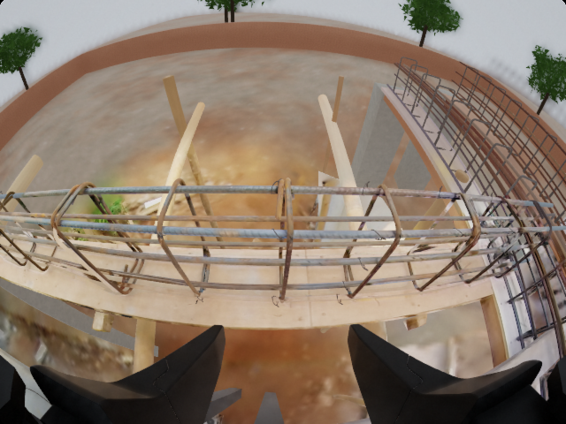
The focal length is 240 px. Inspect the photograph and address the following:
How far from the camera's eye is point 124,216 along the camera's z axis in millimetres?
383

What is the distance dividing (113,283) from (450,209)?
104.5 centimetres

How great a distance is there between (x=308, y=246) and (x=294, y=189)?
15.2cm

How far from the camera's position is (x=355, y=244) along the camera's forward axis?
468 mm

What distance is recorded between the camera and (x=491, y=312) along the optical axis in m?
0.480

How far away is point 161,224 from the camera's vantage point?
11.29 inches

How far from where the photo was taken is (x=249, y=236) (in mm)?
298

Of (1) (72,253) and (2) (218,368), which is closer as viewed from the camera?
(2) (218,368)

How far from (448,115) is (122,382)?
109.7 cm

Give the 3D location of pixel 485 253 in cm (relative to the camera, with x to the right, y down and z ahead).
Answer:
(40.8, 8.3, 36.5)

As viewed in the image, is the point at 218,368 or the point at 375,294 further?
the point at 375,294

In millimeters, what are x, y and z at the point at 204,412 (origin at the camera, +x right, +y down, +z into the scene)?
(-29, 75, 65)

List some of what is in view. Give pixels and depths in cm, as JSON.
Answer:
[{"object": "dark rebar cage", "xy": [431, 94], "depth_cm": 87.2}]

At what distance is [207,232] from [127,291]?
0.330 metres

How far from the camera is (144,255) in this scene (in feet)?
1.121

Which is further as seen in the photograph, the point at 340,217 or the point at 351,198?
the point at 351,198

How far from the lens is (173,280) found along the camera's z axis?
16.89 inches

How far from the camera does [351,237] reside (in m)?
0.304
